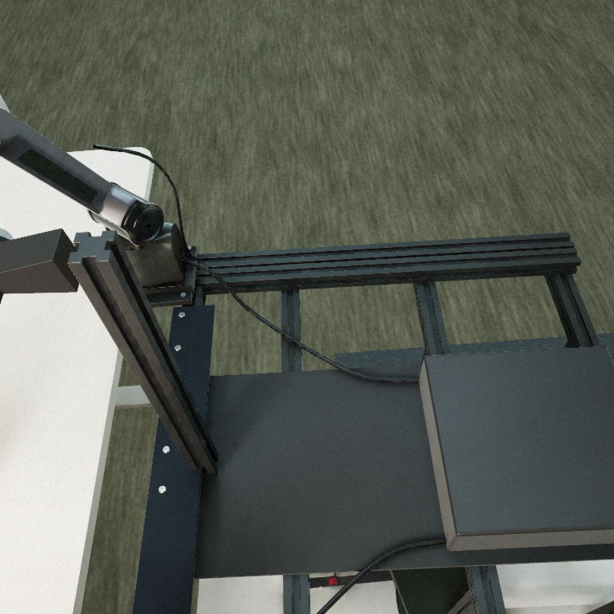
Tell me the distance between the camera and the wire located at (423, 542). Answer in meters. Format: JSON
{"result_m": 0.672}

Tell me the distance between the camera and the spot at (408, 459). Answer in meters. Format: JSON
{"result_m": 0.740}

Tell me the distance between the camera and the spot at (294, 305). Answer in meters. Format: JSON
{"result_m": 0.906}

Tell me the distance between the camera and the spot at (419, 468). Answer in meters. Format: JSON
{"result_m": 0.732}

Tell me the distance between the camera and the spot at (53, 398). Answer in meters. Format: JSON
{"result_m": 0.856}

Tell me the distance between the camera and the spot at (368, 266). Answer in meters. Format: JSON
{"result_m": 0.913}

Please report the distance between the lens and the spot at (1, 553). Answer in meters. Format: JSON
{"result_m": 0.725}

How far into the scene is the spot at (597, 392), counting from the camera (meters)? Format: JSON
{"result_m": 0.707}

